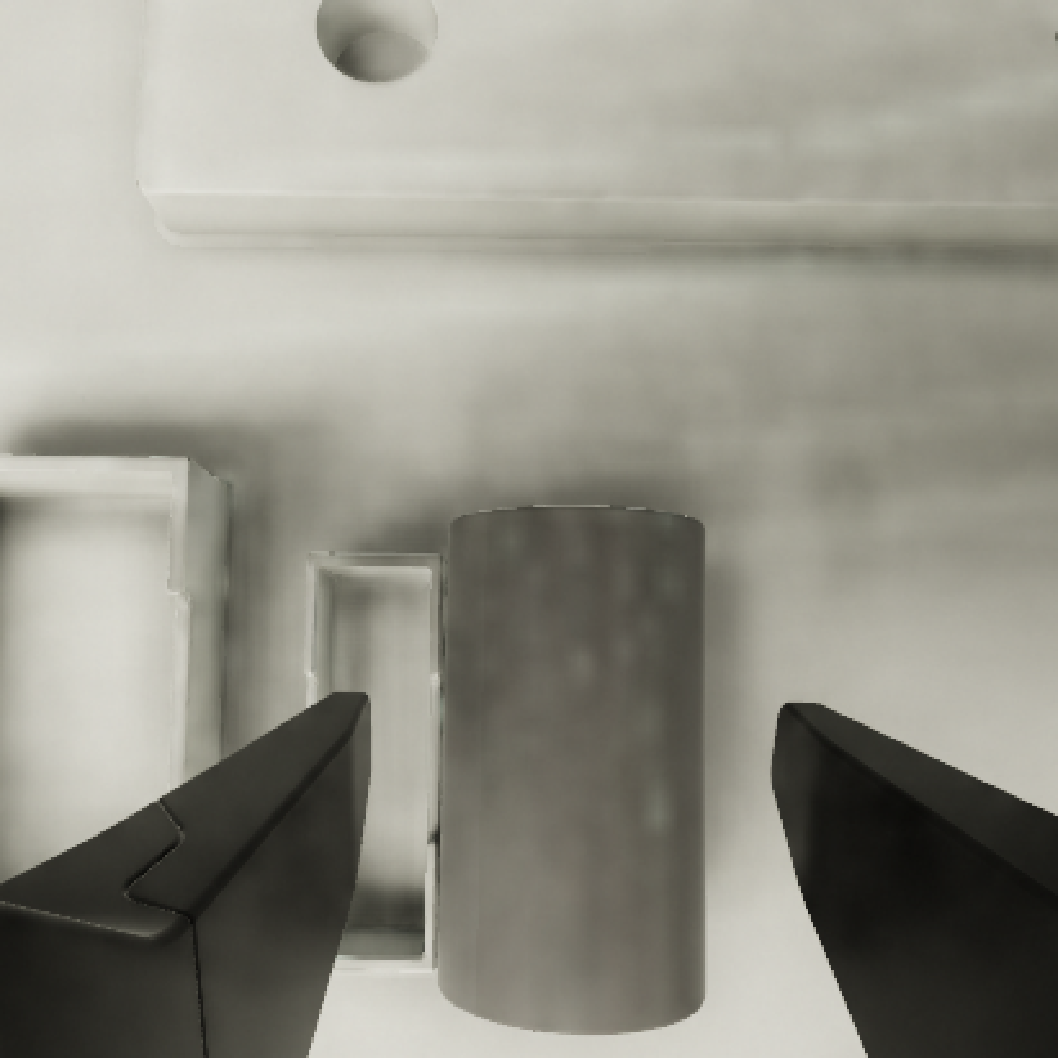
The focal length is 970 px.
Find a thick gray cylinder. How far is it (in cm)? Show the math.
Pixel: (575, 909)
Edges: (571, 504), (571, 1034)
Span in the image = 1034 - 504 = 530 px
Real span: about 5.7 cm
Depth = focal length * real span / span in the image = 970 * 5.7 / 530 = 10.4 cm
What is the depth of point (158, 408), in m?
0.144
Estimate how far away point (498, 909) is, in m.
0.108
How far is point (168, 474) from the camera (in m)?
0.124
